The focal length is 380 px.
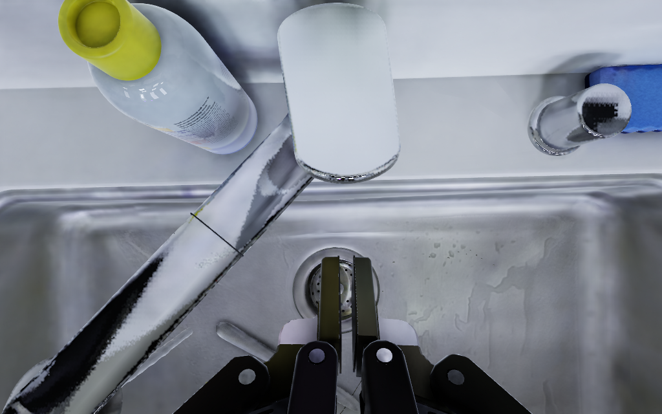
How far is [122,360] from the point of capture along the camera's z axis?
20.3cm

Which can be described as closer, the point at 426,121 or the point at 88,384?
the point at 88,384

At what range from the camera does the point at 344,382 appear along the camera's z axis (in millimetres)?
506

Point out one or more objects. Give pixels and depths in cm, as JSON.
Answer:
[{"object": "bottle", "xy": [185, 81], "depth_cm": 19.8}, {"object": "steel cylinder", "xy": [604, 119], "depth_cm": 29.3}, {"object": "tap lever handle", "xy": [340, 138], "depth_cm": 13.6}, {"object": "utensil", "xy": [247, 341], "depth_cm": 49.8}]

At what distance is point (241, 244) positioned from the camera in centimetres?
23.8

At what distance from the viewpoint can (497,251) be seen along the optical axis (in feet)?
1.64

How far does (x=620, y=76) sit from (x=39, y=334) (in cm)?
67.1

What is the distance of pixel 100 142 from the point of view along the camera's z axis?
358 millimetres

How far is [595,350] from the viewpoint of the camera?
489 mm

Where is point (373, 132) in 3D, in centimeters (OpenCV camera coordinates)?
(1.6, -2.7, 13.7)

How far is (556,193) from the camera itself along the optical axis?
1.536 feet

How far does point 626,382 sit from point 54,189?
68.0 centimetres

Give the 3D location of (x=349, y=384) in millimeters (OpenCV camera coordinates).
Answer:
(25, 237, 506)

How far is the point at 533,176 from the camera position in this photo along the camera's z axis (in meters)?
0.37

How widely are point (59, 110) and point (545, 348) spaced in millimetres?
620

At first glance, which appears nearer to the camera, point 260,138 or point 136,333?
point 136,333

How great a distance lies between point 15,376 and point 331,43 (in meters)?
0.50

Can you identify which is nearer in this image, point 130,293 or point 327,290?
point 327,290
